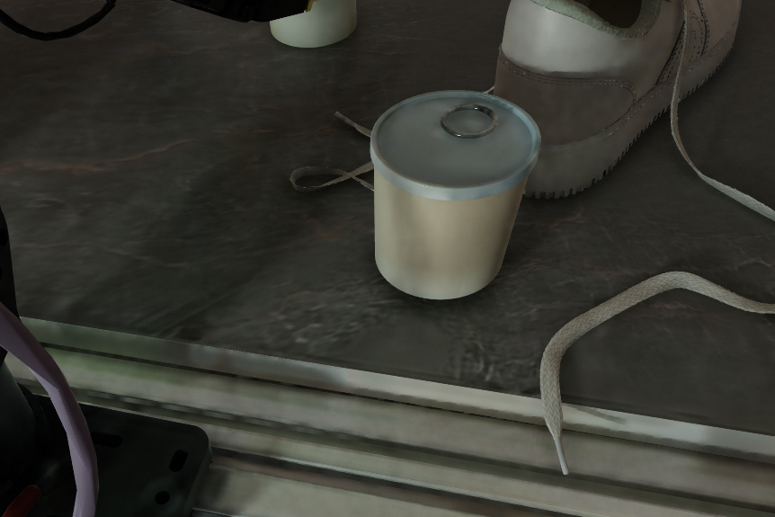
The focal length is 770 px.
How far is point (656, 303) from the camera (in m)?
0.375
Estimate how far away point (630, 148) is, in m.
0.459
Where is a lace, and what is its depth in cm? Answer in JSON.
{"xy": [548, 369], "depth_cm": 34.9}
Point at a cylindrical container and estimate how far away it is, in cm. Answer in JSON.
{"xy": [485, 155], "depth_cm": 33.9}
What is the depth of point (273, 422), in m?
0.373
